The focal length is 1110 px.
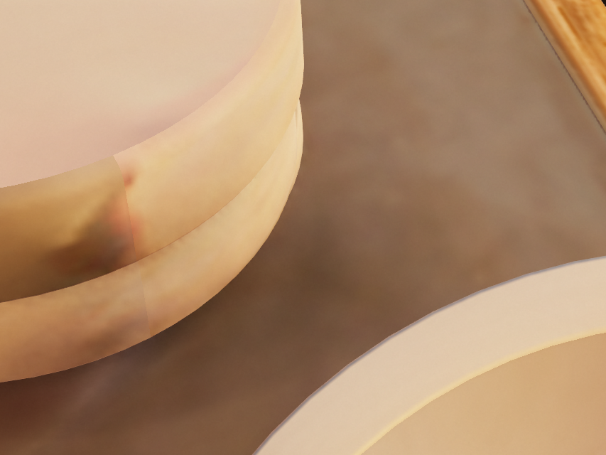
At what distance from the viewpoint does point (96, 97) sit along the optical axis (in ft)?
0.601

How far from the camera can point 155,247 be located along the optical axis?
7.40 inches

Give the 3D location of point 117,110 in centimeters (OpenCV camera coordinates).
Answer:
(-3.0, -1.9, 18.1)

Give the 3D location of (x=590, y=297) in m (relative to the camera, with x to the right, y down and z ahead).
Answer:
(0.029, 0.007, 0.114)

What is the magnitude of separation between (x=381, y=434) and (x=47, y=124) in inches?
3.55

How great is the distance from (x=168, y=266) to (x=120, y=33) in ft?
0.137

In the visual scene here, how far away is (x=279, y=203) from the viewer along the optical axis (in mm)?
223

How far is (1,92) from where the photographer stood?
18.3cm

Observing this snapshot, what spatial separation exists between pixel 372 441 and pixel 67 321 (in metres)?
0.092

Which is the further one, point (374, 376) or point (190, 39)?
point (190, 39)

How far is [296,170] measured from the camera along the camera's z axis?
26.5cm

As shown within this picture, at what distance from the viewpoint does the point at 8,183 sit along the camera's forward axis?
0.169m

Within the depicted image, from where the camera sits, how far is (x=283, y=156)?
0.219 meters

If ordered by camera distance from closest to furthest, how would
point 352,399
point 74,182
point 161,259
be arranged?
1. point 352,399
2. point 74,182
3. point 161,259

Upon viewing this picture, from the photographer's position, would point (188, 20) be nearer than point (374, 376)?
No

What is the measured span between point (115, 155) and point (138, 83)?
0.057ft

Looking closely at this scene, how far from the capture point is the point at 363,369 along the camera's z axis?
114 mm

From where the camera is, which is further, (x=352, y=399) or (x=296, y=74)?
(x=296, y=74)

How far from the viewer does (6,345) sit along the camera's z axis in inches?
7.48

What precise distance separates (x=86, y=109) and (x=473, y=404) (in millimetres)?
91

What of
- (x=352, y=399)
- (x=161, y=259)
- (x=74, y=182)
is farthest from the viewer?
(x=161, y=259)

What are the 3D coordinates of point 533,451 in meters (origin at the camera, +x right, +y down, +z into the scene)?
(0.027, 0.026, 0.129)
